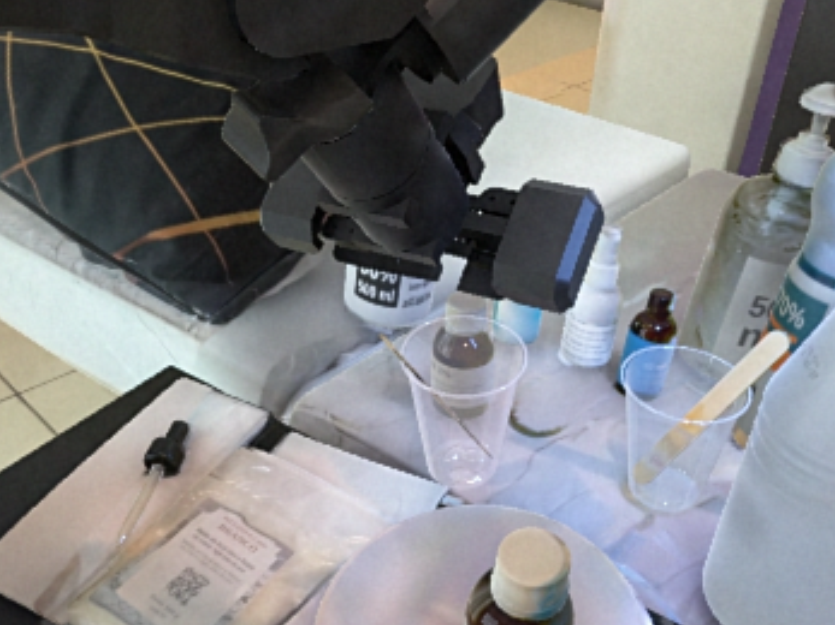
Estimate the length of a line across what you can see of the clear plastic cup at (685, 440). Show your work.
Real size ≈ 9.9 cm
Endpoints: (685, 346), (685, 509)
Apparent size = 509 - 346 = 163 px
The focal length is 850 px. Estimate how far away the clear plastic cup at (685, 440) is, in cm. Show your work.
Distance = focal length * real size / apparent size = 850 * 9.9 / 163 = 51.6 cm
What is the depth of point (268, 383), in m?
0.63
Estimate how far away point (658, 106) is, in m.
2.18
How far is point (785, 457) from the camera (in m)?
0.38
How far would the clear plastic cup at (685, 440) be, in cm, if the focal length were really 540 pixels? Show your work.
Distance = focal length * real size / apparent size = 540 * 9.9 / 163 = 32.8 cm
